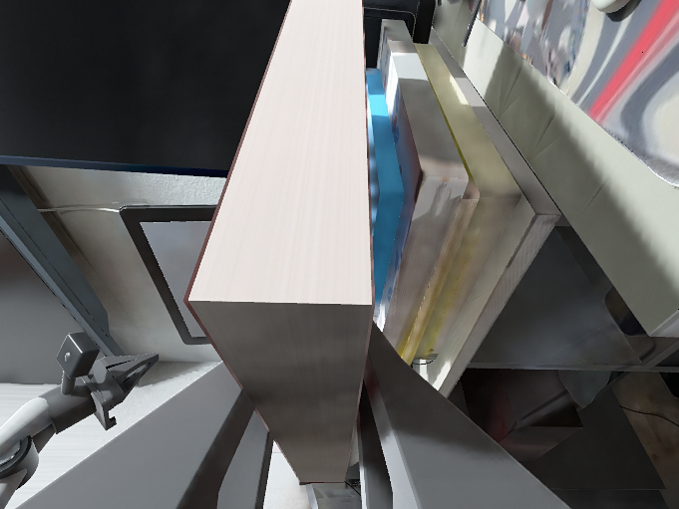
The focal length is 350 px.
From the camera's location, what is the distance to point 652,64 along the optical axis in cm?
11.8

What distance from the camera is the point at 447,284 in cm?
25.0

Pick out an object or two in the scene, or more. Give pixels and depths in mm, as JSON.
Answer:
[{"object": "red book", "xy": [250, 284], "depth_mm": 43}]

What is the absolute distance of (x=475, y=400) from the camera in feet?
2.969

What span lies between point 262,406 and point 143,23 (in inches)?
12.94

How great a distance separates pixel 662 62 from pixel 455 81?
21.2 cm

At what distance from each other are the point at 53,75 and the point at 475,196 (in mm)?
355

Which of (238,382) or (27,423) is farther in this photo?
(27,423)

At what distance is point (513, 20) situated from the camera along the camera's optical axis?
216 millimetres

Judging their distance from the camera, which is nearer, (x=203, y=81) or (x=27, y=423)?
(x=203, y=81)

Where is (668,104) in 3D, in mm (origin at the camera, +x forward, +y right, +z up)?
(112, 109, 50)

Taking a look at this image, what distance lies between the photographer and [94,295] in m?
0.843

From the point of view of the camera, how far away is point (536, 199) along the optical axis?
0.185 m

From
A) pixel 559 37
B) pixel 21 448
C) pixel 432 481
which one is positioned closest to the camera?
pixel 432 481

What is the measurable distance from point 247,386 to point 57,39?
14.34 inches

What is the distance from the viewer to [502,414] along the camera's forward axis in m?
0.763

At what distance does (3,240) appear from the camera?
63.7 centimetres

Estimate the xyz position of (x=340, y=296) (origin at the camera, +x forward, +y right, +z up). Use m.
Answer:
(0.042, 0.000, -0.005)
